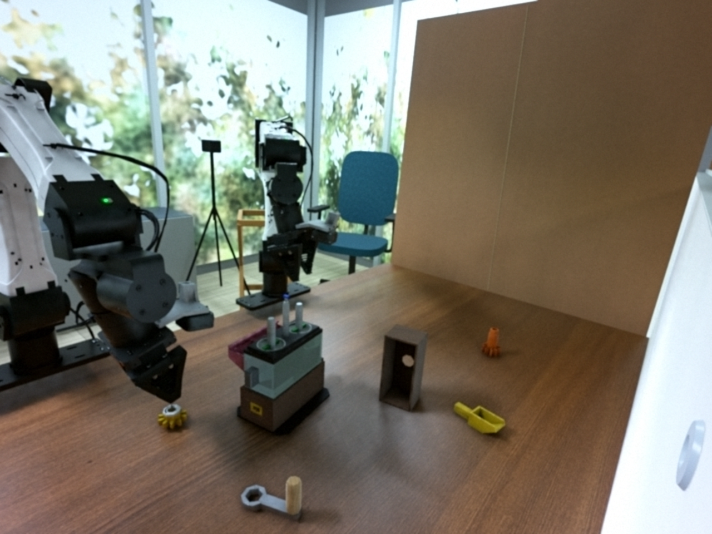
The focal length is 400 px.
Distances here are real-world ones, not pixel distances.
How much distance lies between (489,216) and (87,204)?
104.6cm

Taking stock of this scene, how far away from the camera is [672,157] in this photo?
910 millimetres

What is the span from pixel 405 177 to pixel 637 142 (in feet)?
2.157

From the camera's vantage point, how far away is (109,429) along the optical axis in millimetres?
578

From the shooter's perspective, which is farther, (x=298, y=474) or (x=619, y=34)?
(x=619, y=34)

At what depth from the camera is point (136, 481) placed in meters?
0.495

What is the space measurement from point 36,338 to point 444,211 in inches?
42.59

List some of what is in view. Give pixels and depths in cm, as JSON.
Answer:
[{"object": "cover", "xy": [397, 391], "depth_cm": 70.2}, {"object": "crank", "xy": [270, 503], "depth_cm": 46.6}, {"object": "yellow scoop", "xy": [489, 424], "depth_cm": 60.6}]

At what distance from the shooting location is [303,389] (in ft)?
2.099

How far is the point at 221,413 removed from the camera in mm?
626

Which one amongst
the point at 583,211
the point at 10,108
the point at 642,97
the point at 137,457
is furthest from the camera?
the point at 583,211

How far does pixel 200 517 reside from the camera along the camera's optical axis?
45.4 centimetres

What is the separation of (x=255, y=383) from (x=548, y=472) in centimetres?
42.9

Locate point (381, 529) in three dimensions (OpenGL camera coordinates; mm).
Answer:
(29, -299, -454)

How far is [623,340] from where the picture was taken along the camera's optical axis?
969 mm

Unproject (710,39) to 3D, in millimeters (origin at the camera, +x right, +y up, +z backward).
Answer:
(748, 480, -840)

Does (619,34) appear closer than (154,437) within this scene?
No

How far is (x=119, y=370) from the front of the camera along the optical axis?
71.9 centimetres
